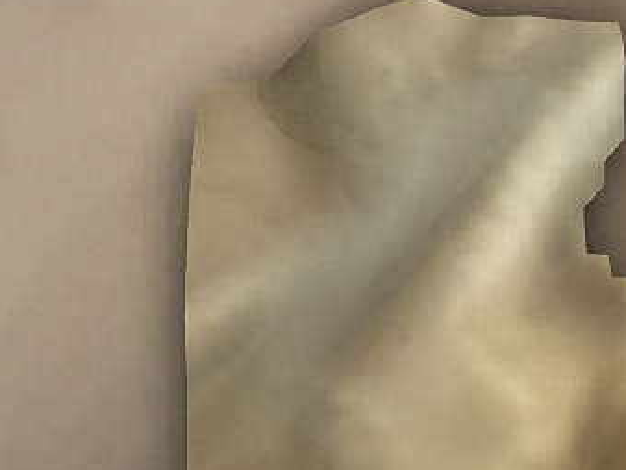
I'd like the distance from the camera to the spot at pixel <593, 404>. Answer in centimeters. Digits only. 12.6
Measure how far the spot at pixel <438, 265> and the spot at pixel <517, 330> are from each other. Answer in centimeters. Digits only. 1.0
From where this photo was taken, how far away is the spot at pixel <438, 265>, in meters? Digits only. 0.129
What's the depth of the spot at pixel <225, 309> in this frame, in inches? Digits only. 5.1
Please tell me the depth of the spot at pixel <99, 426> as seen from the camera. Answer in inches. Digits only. 5.6
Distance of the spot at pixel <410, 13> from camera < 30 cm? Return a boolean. true
